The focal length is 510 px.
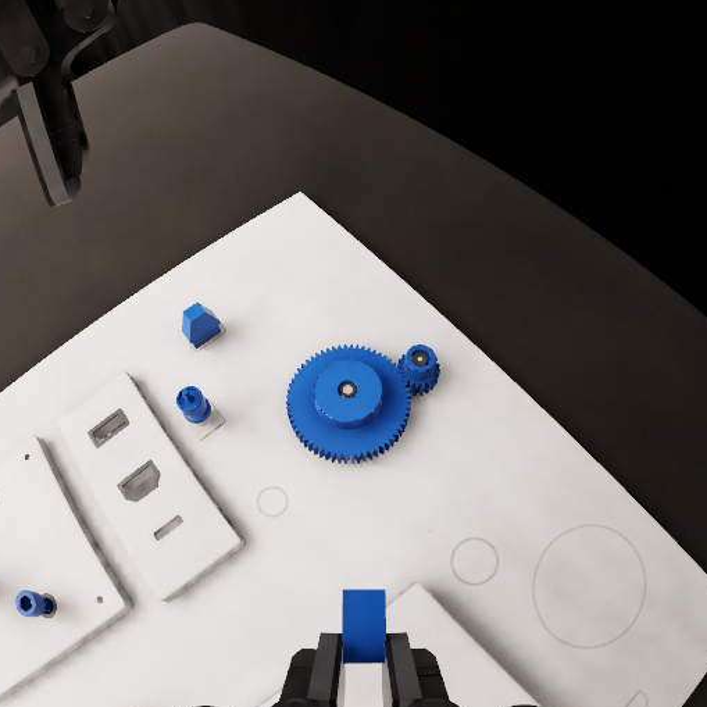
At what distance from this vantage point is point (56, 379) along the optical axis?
10.57 inches

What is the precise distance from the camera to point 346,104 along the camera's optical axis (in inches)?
15.86

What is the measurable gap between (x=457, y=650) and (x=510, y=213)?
0.28 m

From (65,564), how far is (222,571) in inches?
3.20

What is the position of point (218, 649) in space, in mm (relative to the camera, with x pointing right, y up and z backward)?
(-62, -135, -201)

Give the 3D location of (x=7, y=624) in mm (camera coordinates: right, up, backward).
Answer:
(-176, -137, -191)

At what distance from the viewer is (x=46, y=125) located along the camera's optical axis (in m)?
0.11

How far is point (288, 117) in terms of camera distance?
0.40 metres

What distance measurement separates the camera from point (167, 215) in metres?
0.34

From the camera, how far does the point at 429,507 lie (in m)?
0.23

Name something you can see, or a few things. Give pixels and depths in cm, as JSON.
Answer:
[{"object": "small blue gear", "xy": [424, 374], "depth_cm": 24.8}, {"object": "blue block", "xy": [207, 328], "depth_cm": 26.9}]

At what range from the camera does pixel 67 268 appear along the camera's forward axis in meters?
0.32

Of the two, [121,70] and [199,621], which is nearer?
[199,621]

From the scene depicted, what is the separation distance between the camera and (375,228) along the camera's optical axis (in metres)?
0.33

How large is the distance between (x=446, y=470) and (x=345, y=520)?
0.06 m

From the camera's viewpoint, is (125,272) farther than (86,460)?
Yes

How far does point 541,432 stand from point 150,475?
204mm

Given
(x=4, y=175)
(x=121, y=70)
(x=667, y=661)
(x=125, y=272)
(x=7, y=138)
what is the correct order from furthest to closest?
1. (x=121, y=70)
2. (x=7, y=138)
3. (x=4, y=175)
4. (x=125, y=272)
5. (x=667, y=661)
